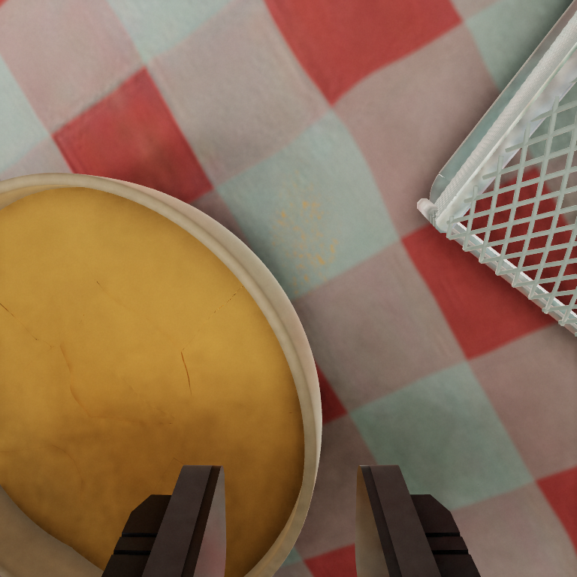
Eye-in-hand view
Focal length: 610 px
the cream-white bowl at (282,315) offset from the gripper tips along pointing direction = 3.4 cm
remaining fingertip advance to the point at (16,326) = 6.3 cm
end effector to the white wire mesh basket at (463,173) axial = 5.5 cm
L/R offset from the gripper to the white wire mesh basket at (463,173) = 4.1 cm right
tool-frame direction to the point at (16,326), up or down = up
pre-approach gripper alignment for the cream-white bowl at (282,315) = 0.2 cm left; 2.9 cm up
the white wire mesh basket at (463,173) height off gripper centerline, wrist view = 5.8 cm up
